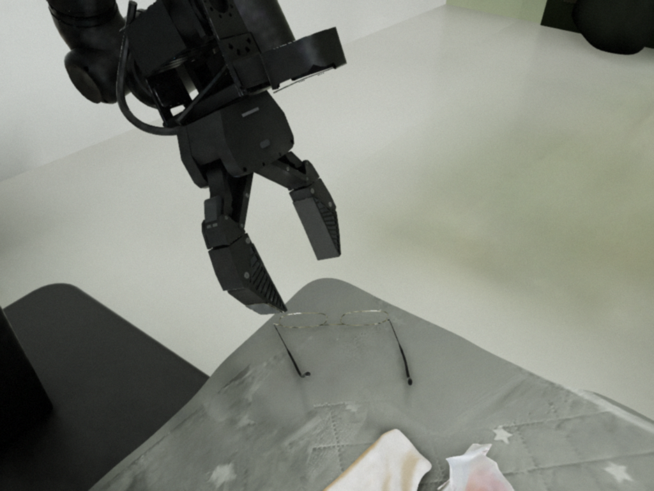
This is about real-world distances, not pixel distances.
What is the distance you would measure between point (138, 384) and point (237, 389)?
43.2 cm

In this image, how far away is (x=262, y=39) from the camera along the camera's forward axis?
0.47m

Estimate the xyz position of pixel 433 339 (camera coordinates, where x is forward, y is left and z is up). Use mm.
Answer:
(683, -141, -125)

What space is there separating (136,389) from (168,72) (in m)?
0.68

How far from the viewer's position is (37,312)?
1093 millimetres

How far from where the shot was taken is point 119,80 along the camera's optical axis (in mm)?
437

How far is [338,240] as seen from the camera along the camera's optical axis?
50.4cm

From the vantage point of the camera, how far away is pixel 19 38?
1914mm

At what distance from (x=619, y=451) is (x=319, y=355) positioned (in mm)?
354

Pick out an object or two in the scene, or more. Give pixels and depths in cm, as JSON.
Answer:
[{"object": "eyeglasses", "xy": [294, 321], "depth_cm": 67.9}]

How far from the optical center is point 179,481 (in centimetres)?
52.5

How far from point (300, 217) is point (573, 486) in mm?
396

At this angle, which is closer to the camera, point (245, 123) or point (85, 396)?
point (245, 123)

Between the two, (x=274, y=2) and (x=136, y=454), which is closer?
(x=274, y=2)

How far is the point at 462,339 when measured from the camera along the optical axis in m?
0.69

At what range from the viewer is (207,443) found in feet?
1.83

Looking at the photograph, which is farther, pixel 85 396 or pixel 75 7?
pixel 85 396

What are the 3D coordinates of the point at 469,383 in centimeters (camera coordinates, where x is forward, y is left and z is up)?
(63.0, -17.5, -16.9)
